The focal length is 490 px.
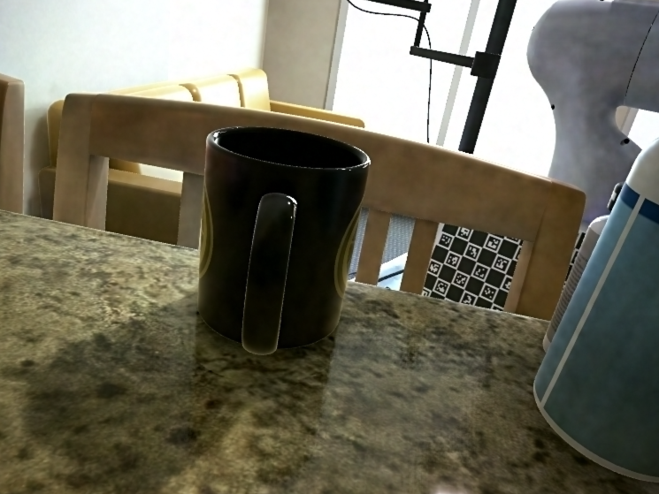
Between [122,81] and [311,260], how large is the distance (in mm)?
1616

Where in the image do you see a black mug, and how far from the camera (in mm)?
(268, 256), 195 mm

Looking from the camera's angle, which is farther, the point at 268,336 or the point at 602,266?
the point at 268,336

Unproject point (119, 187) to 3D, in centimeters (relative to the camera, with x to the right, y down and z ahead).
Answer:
(-53.1, -15.0, 124.6)

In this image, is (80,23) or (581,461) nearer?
(581,461)

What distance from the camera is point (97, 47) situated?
1.435 m

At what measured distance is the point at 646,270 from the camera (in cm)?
16.7

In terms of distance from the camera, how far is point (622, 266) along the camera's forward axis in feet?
0.575

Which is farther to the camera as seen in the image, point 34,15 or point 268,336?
point 34,15

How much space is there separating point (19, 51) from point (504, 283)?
3.869 feet

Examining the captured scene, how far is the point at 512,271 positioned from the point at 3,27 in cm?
116.7

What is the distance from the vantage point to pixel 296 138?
0.288 meters

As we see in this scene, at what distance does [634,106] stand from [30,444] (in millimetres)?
635

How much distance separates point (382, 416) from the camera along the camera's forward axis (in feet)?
0.733

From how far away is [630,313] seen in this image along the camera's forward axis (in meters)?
0.173

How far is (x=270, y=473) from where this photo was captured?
18.6 centimetres

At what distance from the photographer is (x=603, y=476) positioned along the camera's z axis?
211mm

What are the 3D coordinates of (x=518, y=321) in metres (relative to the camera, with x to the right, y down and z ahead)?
(0.125, 0.049, 0.326)
